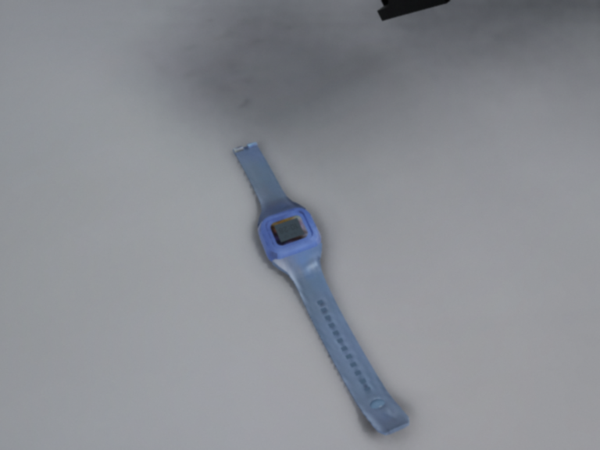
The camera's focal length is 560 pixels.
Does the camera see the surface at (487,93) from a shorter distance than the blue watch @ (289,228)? No.
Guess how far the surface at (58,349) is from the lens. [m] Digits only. 0.305
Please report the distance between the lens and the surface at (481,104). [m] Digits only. 0.421
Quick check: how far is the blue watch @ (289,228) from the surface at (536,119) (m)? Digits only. 0.207
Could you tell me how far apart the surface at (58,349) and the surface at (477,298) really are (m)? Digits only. 0.233
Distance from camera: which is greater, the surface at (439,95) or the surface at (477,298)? surface at (439,95)
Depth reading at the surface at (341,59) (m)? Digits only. 0.456
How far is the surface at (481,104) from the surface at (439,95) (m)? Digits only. 0.032
